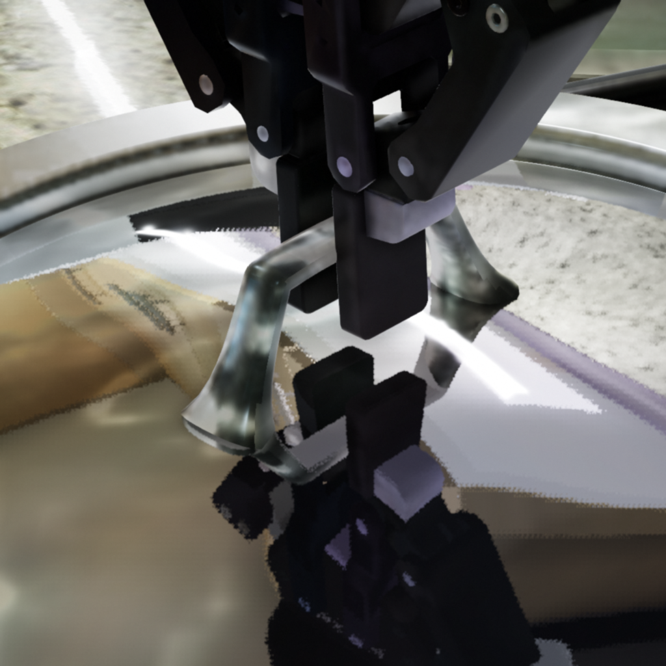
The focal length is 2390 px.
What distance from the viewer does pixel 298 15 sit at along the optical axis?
1.648 ft

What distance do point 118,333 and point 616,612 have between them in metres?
0.15

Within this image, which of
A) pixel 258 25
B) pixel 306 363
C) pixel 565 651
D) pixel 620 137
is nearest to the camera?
pixel 565 651

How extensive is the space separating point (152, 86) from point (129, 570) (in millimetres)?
566

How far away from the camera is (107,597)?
1.579 feet

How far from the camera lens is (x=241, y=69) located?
52.1 cm

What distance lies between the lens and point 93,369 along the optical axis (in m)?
0.55

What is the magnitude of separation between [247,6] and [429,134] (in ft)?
0.17

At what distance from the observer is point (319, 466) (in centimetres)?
50.6

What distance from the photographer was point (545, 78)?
0.47 m

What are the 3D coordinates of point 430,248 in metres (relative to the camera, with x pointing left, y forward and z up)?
(-0.023, 0.557, 0.020)

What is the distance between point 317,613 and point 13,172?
0.696ft

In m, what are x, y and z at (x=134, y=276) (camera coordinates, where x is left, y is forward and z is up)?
(0.049, 0.586, 0.014)

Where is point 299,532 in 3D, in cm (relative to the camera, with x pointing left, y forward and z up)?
(0.7, 49.0, -4.1)

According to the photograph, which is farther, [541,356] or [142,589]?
[541,356]

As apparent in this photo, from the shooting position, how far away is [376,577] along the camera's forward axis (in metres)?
0.48

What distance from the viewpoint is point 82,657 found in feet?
1.54

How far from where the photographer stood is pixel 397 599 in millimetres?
474

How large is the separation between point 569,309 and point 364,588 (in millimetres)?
110

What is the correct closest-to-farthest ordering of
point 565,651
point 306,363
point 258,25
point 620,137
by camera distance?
1. point 565,651
2. point 258,25
3. point 306,363
4. point 620,137

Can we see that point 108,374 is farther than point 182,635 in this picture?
Yes

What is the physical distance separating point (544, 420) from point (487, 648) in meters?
0.07

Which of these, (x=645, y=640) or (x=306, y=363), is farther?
(x=306, y=363)
